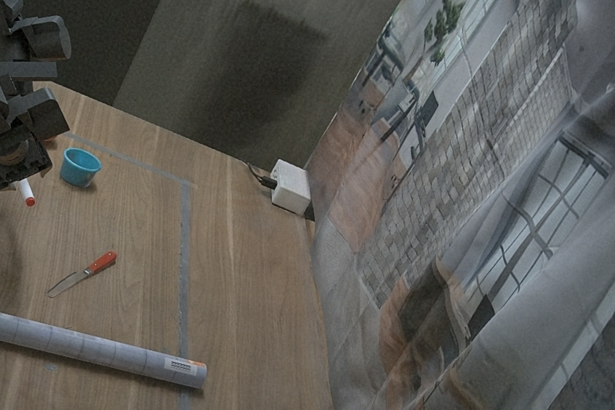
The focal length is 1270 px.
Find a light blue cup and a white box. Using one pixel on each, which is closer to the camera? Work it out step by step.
Light blue cup: at (86, 165), depth ≈ 238.5 cm
White box: at (288, 185), depth ≈ 265.9 cm
Compare the depths: 238.5 < 265.9
Closer: light blue cup
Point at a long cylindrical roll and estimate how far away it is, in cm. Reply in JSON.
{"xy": [41, 333], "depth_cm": 183.7}
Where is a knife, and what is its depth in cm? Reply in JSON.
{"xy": [50, 293], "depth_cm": 199.8}
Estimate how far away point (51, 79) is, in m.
2.038
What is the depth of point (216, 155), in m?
2.750
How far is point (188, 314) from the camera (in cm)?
213.1
